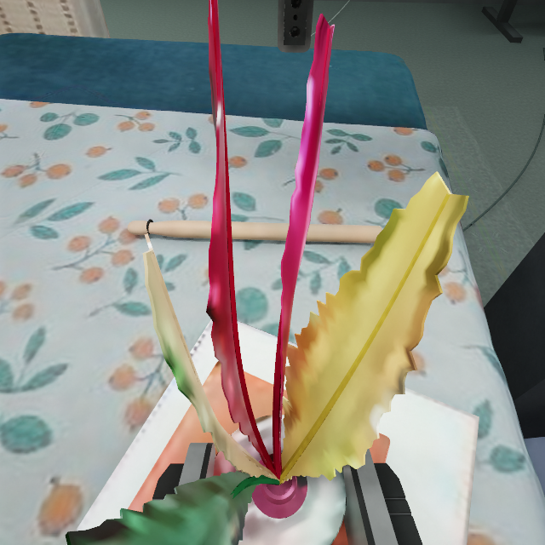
The distance between the lens and the wooden stick at pixel (201, 226) is 34.3 centimetres.
The direct distance between the wooden stick at pixel (201, 226) and the feather-like ornament at pixel (373, 360) works out to 30.5 centimetres.
When the feather-like ornament at pixel (373, 360) and the surface at (258, 65) are compared by camera distance, the farther is the surface at (258, 65).
In the comparison between the surface at (510, 187) and the surface at (200, 283), the closer to the camera is the surface at (200, 283).
Measured point to point, the surface at (422, 232) and the surface at (200, 283) are 29.0 centimetres apart.
From where the picture was taken, the surface at (422, 232) is about 4.3 centimetres away.
